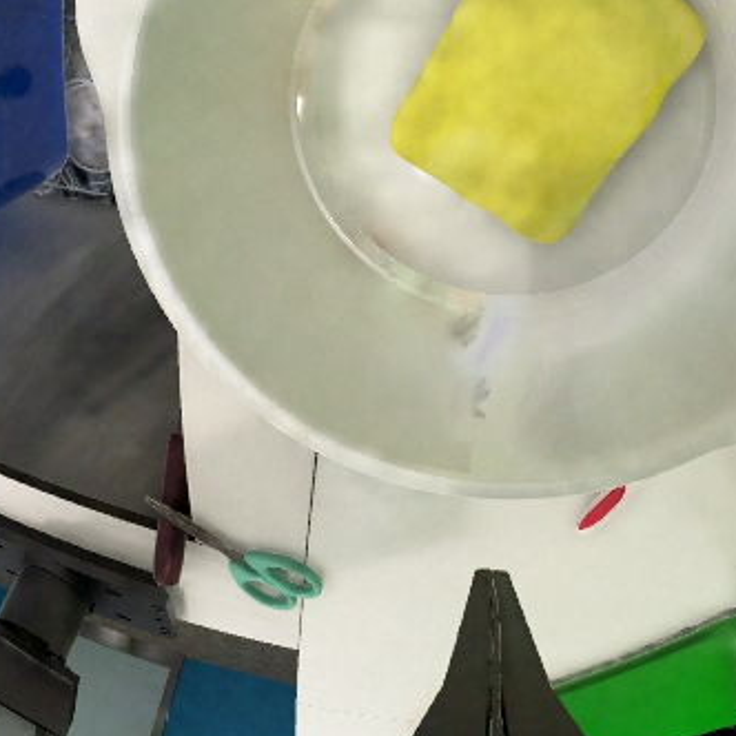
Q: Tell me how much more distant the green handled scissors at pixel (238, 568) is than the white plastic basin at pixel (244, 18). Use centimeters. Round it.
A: 21 centimetres
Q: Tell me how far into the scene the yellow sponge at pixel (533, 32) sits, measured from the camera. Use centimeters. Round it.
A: 14 centimetres
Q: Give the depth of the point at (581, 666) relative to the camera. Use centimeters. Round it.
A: 40 centimetres
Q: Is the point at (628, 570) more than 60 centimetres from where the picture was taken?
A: nope
